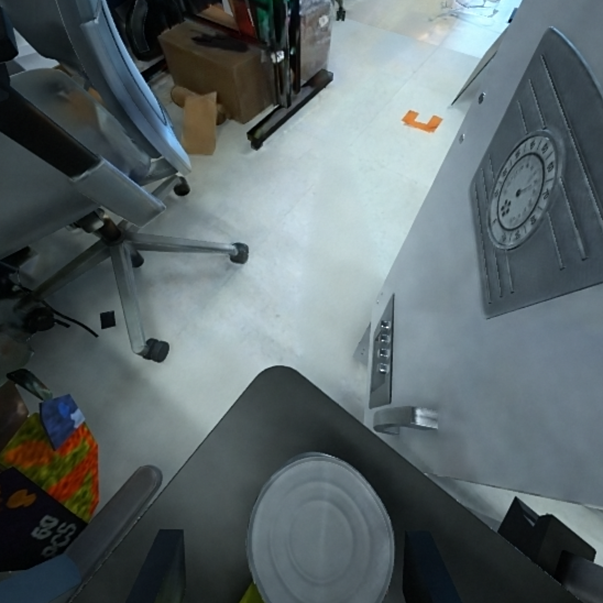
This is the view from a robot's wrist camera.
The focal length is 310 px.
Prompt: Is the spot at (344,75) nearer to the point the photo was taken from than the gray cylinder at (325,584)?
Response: no

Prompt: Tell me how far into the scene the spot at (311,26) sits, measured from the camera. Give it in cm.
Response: 123.3cm

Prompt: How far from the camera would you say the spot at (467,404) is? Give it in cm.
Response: 18.7cm

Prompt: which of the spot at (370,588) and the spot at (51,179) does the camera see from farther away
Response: the spot at (51,179)

